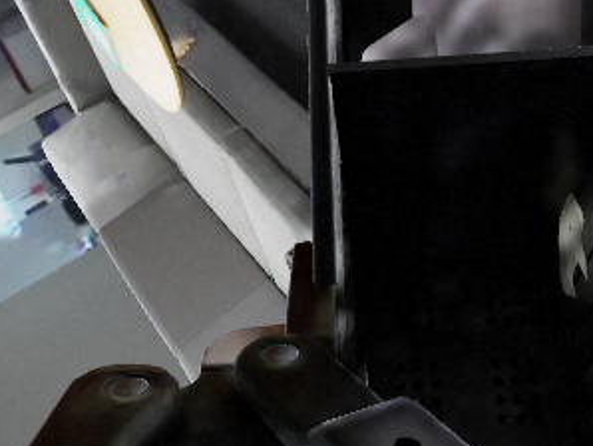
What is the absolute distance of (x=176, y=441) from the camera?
0.369 ft

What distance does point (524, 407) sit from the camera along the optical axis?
0.226 metres

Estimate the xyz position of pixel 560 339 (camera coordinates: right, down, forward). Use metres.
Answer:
(0.067, 0.029, 0.229)

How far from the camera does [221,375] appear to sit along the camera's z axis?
4.96 inches

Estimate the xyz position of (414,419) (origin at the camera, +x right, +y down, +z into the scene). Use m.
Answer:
(0.012, 0.020, 0.096)

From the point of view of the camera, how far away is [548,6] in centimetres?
18.4

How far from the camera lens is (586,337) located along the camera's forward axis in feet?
0.688

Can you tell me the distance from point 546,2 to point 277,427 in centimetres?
11.7

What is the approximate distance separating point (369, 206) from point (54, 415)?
4.48 inches

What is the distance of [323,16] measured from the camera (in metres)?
0.163

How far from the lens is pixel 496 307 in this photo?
23.6 centimetres

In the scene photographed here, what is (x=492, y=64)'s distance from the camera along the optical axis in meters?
0.157

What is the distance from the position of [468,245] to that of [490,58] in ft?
0.279

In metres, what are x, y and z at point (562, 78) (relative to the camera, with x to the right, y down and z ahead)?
(0.048, -0.026, 0.161)

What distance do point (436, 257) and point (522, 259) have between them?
0.076 ft

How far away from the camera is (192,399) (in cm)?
12.0

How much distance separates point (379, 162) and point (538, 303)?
7.3cm
